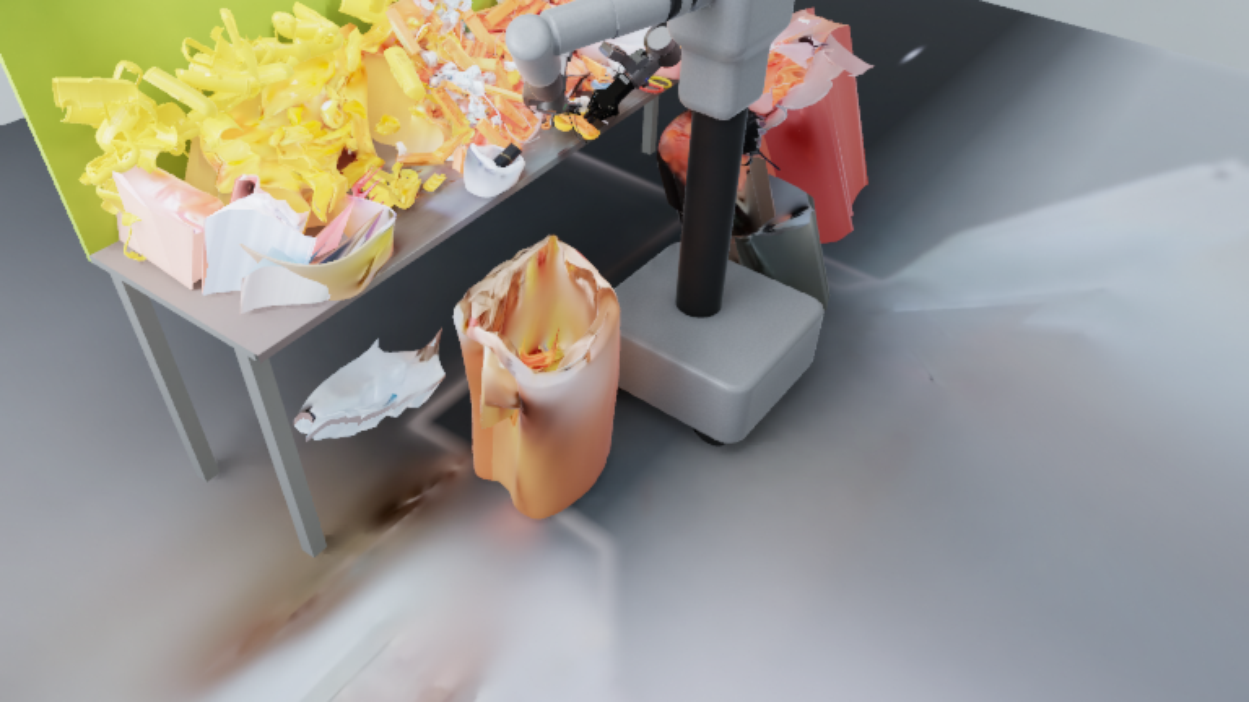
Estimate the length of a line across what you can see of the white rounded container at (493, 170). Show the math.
True size ≈ 12.7 cm
Endpoints: (463, 168), (520, 173)
Size in pixels = √((520 − 463)² + (173 − 168)²) = 57 px
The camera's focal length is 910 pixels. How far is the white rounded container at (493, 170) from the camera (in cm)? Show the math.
Distance from the camera = focal length × true size / size in pixels = 910 × 12.7 / 57 = 202.8 cm
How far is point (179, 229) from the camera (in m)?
1.69
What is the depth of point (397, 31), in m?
2.10
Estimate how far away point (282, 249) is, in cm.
173.7
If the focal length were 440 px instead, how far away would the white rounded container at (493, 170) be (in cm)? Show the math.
Distance from the camera = focal length × true size / size in pixels = 440 × 12.7 / 57 = 98.0 cm
